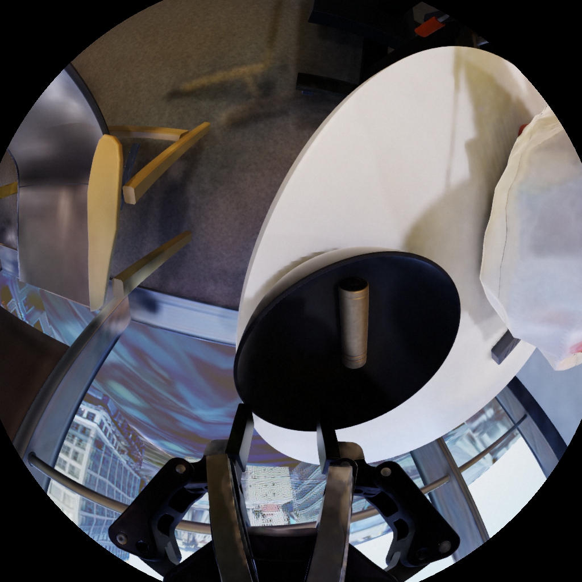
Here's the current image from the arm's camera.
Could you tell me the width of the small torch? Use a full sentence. In reality, the small torch is 2.3cm wide.
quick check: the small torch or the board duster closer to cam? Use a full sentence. From the camera's viewpoint, the closer of the small torch and the board duster is the small torch.
